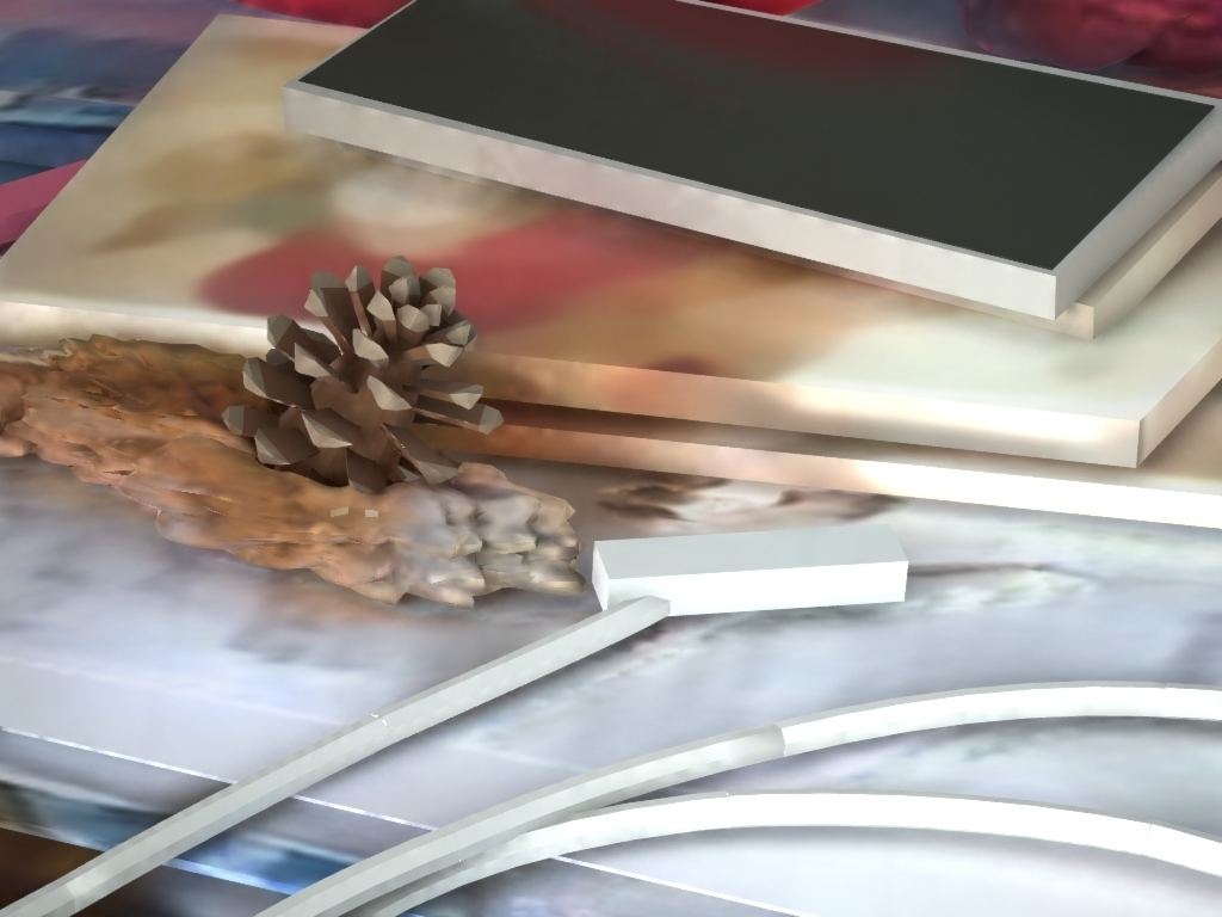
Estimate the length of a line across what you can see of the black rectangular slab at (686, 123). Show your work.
Physical size ~ 15.4 cm
Opposite edges: (327, 56), (1164, 214)
Size in pixels = sqrt((1164 - 327)**2 + (214 - 56)**2) = 852 px
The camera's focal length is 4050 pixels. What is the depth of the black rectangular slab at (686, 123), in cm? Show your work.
Depth = focal length * physical size / size in pixels = 4050 * 15.4 / 852 = 73.2 cm
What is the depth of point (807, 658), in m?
0.594
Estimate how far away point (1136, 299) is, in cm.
66.8
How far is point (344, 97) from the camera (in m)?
0.708
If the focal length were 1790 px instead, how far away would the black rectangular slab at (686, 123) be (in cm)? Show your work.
Depth = focal length * physical size / size in pixels = 1790 * 15.4 / 852 = 32.4 cm
